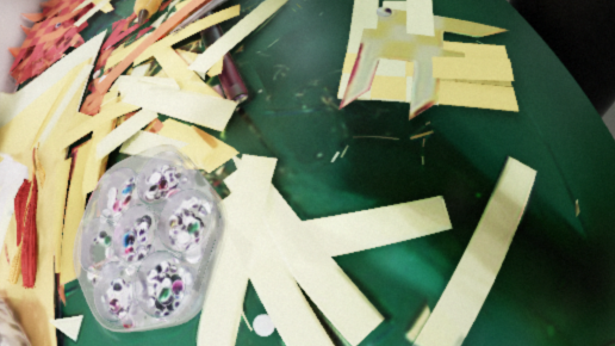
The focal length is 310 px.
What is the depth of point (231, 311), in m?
0.128
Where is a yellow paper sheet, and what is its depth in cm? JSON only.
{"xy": [26, 310], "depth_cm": 12.4}
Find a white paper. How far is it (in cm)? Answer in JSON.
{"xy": [8, 171], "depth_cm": 18.2}
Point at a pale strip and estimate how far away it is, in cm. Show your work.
Position in the image: (304, 265)
Edges: (295, 279), (327, 252)
Apparent span = sqrt((327 - 295)^2 + (279 - 252)^2) = 42 px
Real span ≈ 1.8 cm
Depth = focal length * real span / apparent span = 310 * 1.8 / 42 = 13.3 cm
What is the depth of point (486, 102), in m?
0.164
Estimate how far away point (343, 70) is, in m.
0.183
